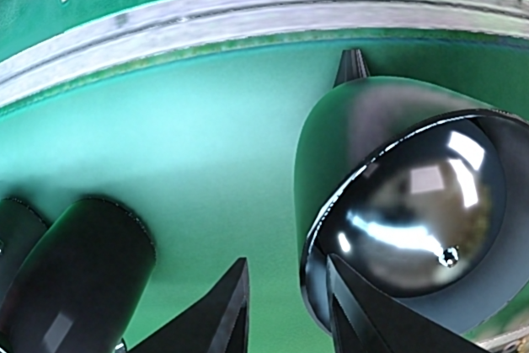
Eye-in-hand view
[INFO] planar fingertip move to the surface at (360, 9): 6.8 cm to the right; 10.8 cm up
[INFO] planar fingertip move to the black jug at (63, 334): 16.6 cm to the left; 9.6 cm down
[INFO] planar fingertip move to the surface at (349, 117): 2.8 cm to the right; 4.7 cm up
